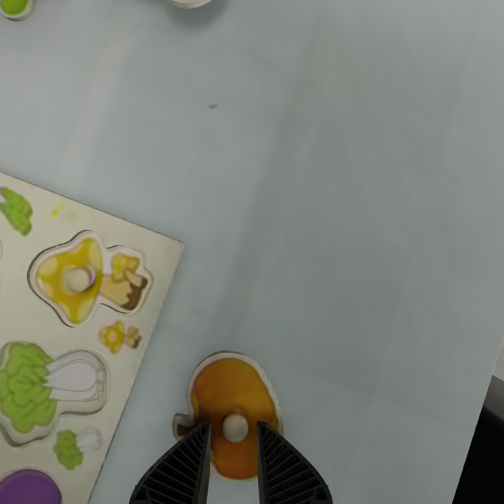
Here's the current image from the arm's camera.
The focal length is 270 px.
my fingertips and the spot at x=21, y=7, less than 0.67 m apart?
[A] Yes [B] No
[A] Yes
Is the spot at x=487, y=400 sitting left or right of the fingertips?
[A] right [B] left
[A] right
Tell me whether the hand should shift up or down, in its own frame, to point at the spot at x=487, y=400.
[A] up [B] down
[B] down
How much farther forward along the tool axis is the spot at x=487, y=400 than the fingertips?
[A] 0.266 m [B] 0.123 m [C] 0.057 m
[B] 0.123 m
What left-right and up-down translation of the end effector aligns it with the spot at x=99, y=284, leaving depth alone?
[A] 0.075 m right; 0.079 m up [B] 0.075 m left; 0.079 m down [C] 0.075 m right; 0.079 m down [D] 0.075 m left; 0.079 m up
[D] 0.075 m left; 0.079 m up
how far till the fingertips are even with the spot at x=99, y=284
0.009 m
